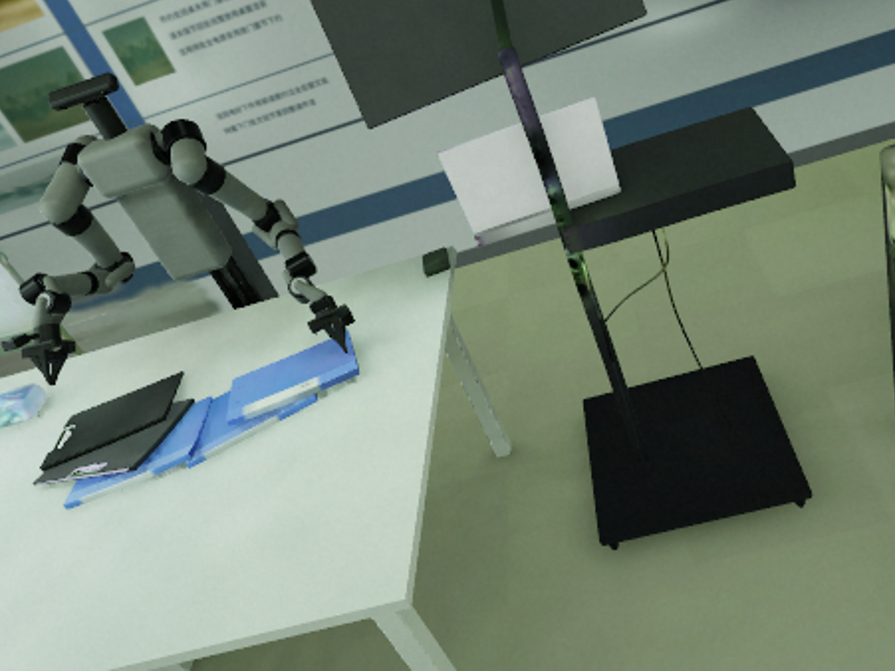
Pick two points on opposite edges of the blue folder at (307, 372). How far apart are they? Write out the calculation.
Physical span ≈ 30.9 cm
Edge pixels: (228, 405), (355, 352)
Span in the image = sqrt((355 - 228)^2 + (405 - 352)^2) = 138 px
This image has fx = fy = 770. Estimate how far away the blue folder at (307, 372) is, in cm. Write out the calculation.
Depth = focal length * physical span / span in the image = 770 * 30.9 / 138 = 172.4 cm
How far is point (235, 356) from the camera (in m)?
2.051
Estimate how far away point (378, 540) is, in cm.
136.1
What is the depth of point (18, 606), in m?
1.514
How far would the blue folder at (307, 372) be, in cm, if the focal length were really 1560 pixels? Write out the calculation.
Depth = focal length * physical span / span in the image = 1560 * 30.9 / 138 = 349.3 cm
